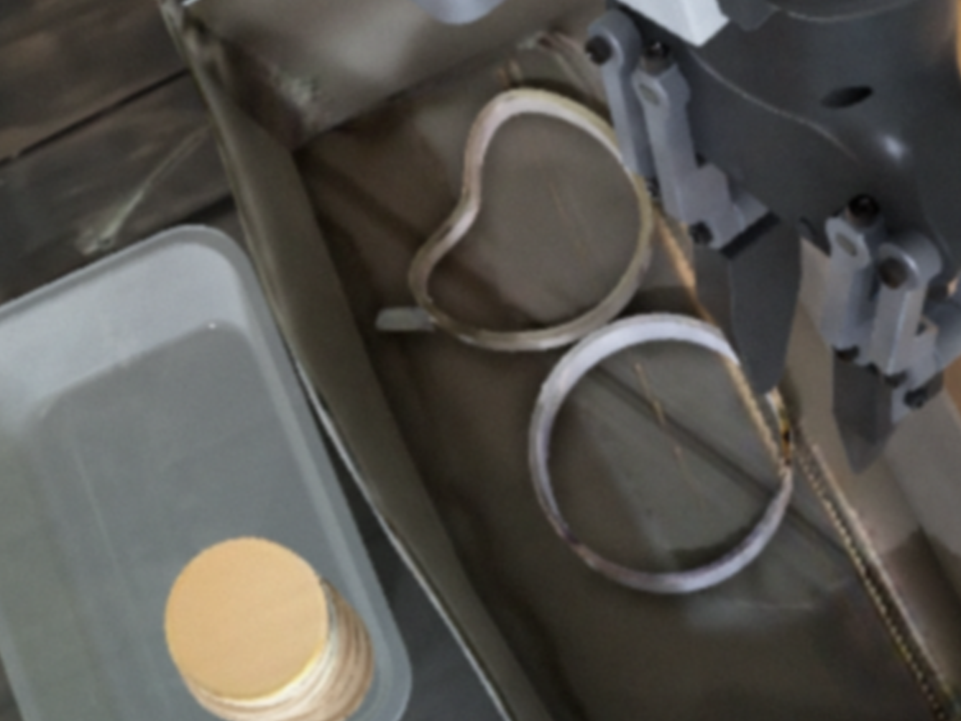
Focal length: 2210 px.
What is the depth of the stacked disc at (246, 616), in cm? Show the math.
Physical span ≈ 4.7 cm
Edges: (246, 536), (246, 703)
Span in the image = 703 - 536 = 167 px
Depth = focal length · physical span / span in the image = 2210 · 4.7 / 167 = 62.2 cm
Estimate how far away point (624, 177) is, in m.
0.739
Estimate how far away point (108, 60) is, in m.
0.796
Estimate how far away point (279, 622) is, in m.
0.628
